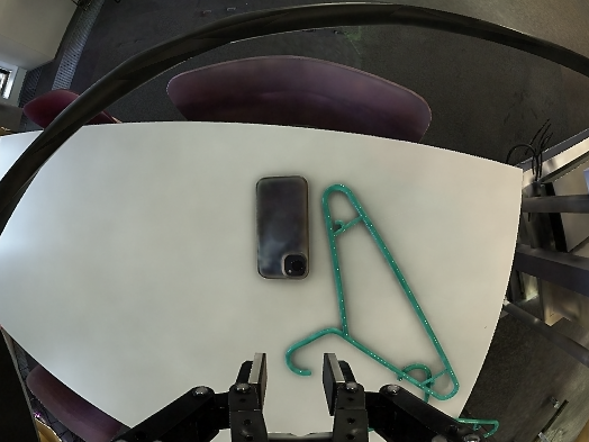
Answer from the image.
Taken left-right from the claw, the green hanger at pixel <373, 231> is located 11.9 centimetres to the right.
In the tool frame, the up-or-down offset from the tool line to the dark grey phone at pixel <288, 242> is 5.7 centimetres up.
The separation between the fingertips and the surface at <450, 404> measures 44.2 centimetres.
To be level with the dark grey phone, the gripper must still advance 25.2 centimetres.
